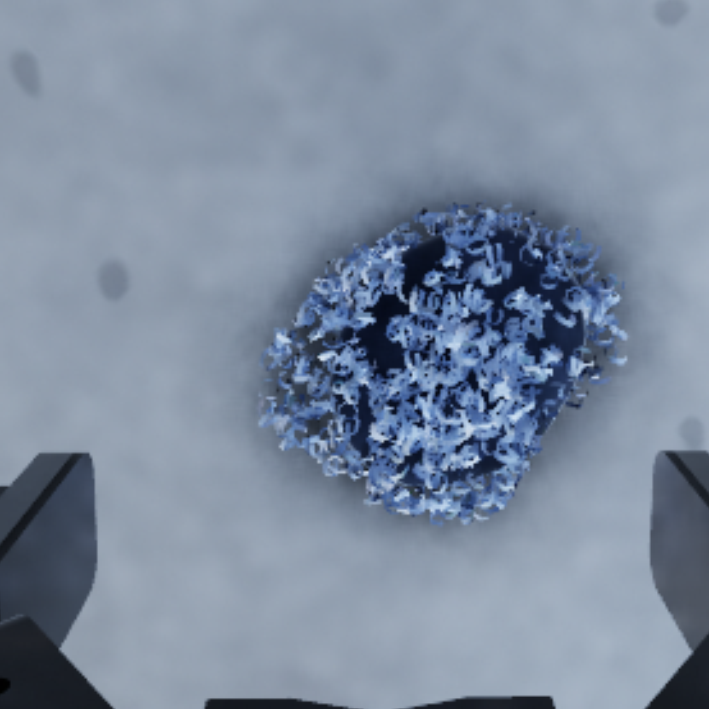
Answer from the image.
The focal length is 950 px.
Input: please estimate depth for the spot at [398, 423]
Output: The depth of the spot at [398, 423] is 19.9 cm.
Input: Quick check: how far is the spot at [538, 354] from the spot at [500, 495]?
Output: The distance of the spot at [538, 354] from the spot at [500, 495] is about 3.2 cm.
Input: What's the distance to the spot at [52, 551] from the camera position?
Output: From the lens, the spot at [52, 551] is about 13.1 cm away.
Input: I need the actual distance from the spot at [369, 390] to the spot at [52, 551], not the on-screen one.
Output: The spot at [369, 390] and the spot at [52, 551] are 8.3 cm apart.
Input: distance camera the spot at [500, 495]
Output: The z-distance from the camera to the spot at [500, 495] is 20.4 cm.
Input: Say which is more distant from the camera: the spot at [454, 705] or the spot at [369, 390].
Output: Between the spot at [454, 705] and the spot at [369, 390], the more distant from the lens is the spot at [369, 390].
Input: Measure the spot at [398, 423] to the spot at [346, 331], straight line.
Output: The actual distance between the spot at [398, 423] and the spot at [346, 331] is close to 2.2 cm.
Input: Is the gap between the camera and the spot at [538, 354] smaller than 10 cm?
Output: nope
